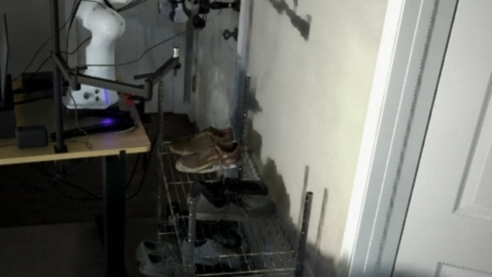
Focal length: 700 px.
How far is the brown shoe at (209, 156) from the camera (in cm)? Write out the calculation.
Physical span ≈ 27.8 cm
Endpoints: (176, 163), (241, 151)
Span in pixels = √((241 − 176)² + (163 − 151)²) = 66 px
Depth = focal length × physical span / span in pixels = 700 × 27.8 / 66 = 294.8 cm
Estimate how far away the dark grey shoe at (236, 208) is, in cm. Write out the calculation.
Physical span ≈ 10.5 cm
Endpoints: (236, 192), (237, 220)
Span in pixels = √((237 − 236)² + (220 − 192)²) = 28 px
Depth = focal length × physical span / span in pixels = 700 × 10.5 / 28 = 262.5 cm
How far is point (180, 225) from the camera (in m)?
3.253
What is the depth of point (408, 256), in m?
2.098
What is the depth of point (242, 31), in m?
3.182
